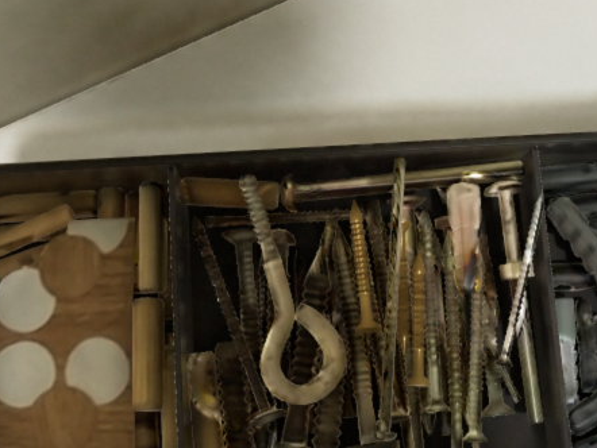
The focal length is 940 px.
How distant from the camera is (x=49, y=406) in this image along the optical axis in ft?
0.834

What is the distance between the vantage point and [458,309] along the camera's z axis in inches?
10.09

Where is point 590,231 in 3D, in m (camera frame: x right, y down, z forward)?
(0.080, 0.002, 0.253)

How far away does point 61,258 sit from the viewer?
262mm

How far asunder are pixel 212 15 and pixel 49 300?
0.849 feet

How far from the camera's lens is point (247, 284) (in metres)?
0.253

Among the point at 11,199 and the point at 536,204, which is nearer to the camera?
the point at 536,204

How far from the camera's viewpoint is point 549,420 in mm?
251

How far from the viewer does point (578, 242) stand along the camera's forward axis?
0.830 ft

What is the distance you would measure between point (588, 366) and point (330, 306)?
0.074 metres

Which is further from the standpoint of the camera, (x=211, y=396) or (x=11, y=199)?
(x=11, y=199)

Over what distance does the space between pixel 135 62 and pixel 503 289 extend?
29.4 centimetres

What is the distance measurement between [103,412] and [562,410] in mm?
121

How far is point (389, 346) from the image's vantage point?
240 mm

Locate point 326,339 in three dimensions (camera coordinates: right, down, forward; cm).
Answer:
(0.7, 3.0, 24.4)

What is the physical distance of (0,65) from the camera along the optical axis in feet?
1.418
